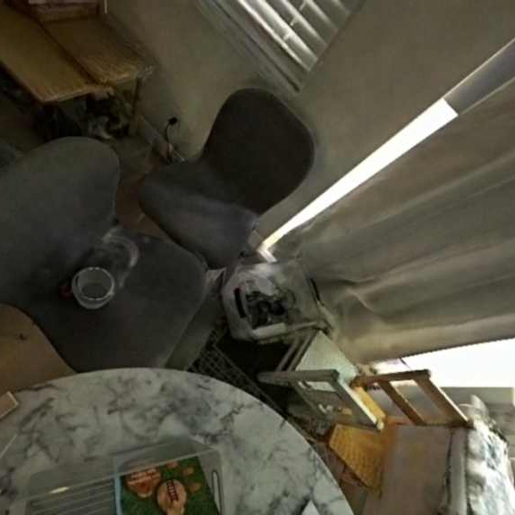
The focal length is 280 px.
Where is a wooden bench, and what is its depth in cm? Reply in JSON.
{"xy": [101, 48], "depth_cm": 116.5}
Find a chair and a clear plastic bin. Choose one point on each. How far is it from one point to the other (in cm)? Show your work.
Chair: at (240, 156), depth ≈ 114.6 cm
Clear plastic bin: at (73, 490), depth ≈ 41.4 cm
Offset in the image plane ≈ 81.6 cm
Depth offset = 114.6 - 41.4 = 73.2 cm
Straight-line distance = √(offset in the image plane² + depth offset²) = √(81.6² + 73.2²) = 109.6 cm
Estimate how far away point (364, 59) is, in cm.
85.9
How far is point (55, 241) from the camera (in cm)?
71.3
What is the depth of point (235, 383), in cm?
133.1
